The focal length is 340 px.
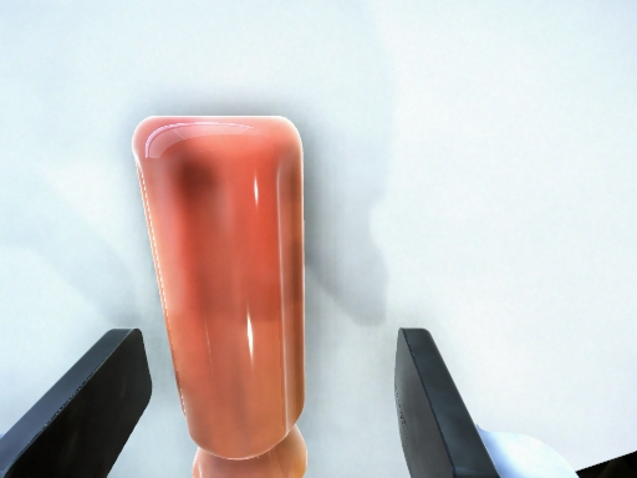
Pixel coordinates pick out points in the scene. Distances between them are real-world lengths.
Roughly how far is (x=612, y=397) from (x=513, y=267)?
60 millimetres

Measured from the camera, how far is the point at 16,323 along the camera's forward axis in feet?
0.313

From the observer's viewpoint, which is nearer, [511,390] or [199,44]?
[199,44]

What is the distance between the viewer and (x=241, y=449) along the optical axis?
7.2 centimetres

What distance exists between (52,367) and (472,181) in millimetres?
129

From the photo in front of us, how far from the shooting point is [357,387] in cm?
10.3

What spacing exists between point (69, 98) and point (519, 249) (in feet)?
0.374

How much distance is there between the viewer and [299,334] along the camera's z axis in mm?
74

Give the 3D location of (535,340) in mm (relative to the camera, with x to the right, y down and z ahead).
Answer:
(63, 29, 98)

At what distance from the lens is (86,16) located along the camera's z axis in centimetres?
7.0

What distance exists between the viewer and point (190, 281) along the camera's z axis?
57 mm

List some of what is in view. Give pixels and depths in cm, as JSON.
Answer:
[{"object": "red screwdriver", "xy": [222, 303], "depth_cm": 6.0}]

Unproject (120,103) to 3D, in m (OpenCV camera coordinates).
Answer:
(-0.045, -0.030, 0.076)

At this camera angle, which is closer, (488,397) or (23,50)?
(23,50)

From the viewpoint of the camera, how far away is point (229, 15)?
0.070 meters

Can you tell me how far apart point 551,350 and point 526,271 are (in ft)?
0.093

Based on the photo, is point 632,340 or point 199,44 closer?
point 199,44

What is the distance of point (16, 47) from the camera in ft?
0.236
